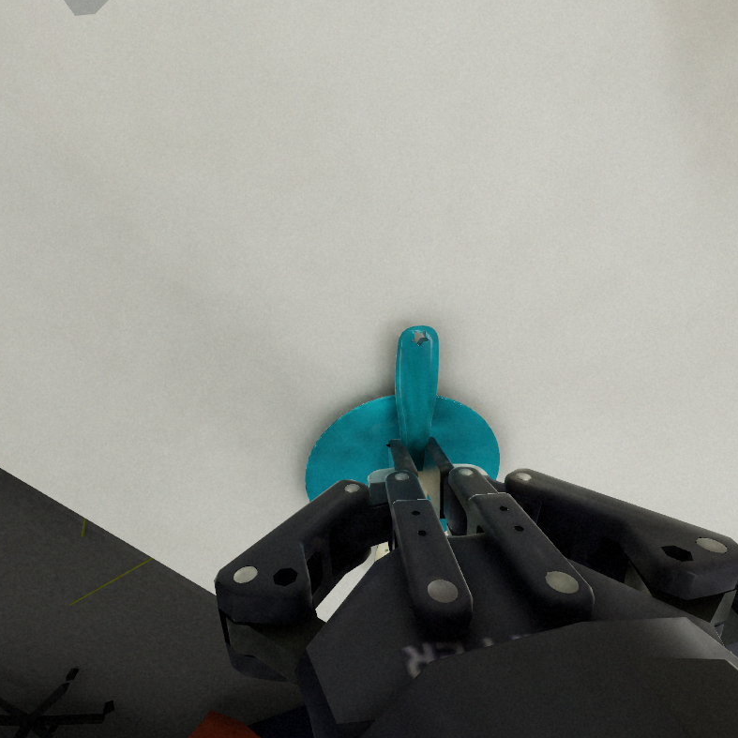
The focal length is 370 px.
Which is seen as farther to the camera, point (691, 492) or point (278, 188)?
point (691, 492)

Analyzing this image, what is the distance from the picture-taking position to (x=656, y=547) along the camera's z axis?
0.090 metres

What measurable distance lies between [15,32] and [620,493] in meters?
0.318

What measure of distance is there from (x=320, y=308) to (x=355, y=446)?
0.231ft

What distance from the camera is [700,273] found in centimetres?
16.6

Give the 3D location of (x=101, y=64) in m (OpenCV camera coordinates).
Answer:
(-0.080, -0.087, 0.116)

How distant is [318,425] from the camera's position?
175 millimetres

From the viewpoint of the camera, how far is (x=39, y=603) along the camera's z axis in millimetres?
1273

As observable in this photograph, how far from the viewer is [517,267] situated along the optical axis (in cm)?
15.6

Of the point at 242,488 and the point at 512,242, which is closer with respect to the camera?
the point at 512,242

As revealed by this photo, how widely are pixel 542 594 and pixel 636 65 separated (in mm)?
160

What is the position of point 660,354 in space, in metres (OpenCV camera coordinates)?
(0.132, -0.002, 0.181)

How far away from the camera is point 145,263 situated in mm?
137

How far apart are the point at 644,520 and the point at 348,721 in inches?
3.62

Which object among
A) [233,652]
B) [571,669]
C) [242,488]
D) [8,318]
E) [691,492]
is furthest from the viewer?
[691,492]

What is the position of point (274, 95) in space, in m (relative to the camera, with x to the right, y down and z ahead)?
(-0.031, -0.082, 0.124)

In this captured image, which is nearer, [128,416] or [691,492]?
[128,416]

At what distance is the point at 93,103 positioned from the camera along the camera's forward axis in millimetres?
119

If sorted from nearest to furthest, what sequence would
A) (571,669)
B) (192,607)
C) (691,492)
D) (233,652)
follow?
(571,669) < (233,652) < (691,492) < (192,607)

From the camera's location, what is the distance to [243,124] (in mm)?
126

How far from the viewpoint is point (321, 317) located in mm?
154

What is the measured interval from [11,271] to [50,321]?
20 millimetres

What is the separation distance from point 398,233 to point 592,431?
0.471ft
